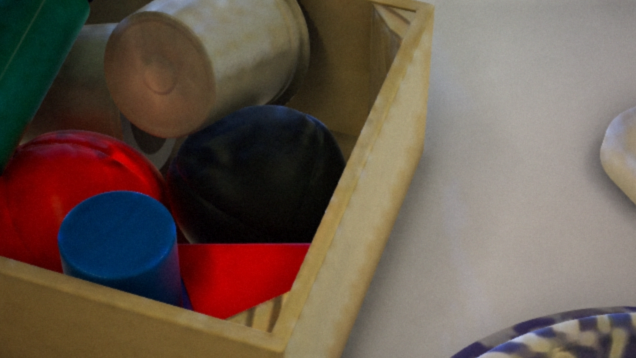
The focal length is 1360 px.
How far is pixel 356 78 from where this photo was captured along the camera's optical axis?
0.423 metres

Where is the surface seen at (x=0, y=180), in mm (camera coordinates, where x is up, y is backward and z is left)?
(0, -379, 89)

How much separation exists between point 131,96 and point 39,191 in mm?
39

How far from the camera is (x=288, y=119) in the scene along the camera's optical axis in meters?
0.384

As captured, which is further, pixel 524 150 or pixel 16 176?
pixel 524 150

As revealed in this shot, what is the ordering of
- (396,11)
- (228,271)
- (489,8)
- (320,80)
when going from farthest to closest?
(489,8) > (320,80) > (396,11) > (228,271)

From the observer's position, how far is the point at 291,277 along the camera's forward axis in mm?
352

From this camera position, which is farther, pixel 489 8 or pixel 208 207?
pixel 489 8

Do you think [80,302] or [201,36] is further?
[201,36]

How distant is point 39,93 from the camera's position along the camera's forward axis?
1.269 ft

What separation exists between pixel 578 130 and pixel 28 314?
19.9 cm

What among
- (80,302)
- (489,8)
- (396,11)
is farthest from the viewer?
(489,8)

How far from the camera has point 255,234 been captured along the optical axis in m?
0.369

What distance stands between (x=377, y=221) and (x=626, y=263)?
79 millimetres

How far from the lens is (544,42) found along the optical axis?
1.570 feet

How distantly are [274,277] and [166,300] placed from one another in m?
0.029

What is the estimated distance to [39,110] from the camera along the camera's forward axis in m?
0.410

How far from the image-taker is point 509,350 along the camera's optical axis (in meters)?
0.340

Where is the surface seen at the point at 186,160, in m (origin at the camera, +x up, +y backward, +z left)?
(0.005, -0.376, 0.036)

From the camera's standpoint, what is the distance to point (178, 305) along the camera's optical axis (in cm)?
35.1

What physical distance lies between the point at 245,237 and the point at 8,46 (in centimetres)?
8.6

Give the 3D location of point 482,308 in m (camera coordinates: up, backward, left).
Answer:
(-0.038, -0.399, -0.048)

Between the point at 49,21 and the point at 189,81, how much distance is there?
47mm
